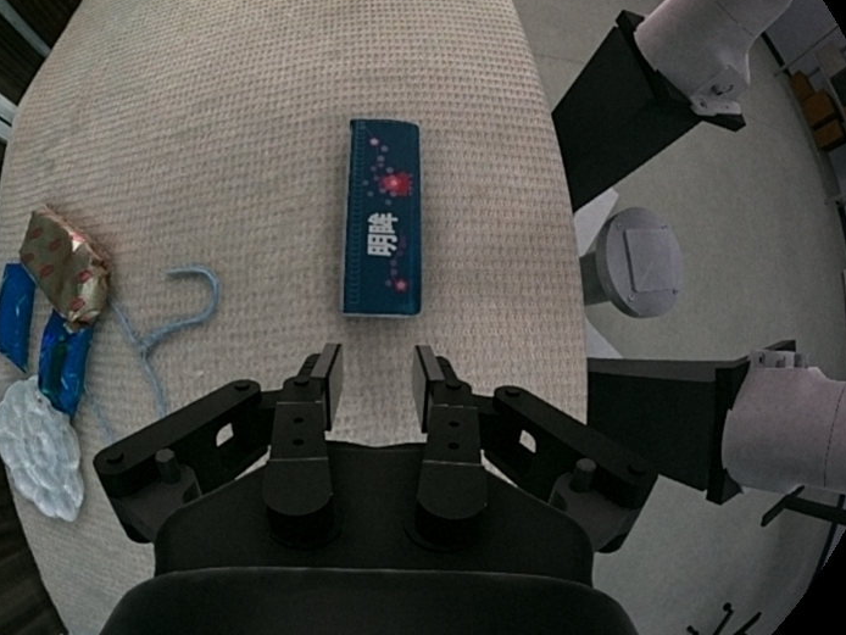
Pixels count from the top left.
Tell me how far into the scene the gold snack packet at (48, 254) sits, measured from the camera. Answer: 9.7 inches
Between the blue packet at (66, 366) and the blue glasses case at (387, 219), how far is it? Answer: 13.1 inches
Would a 1 inch slot accommodate the blue glasses case widthwise? Write 1 for yes and 0 for no. Answer: 0
Estimate how far the light blue bent wire at (173, 271) lies from the gold snack packet at (48, 254) in the physical scene. Answer: 6.1 inches
Quick one: depth of the blue packet at (66, 366)? Answer: 9.6 inches
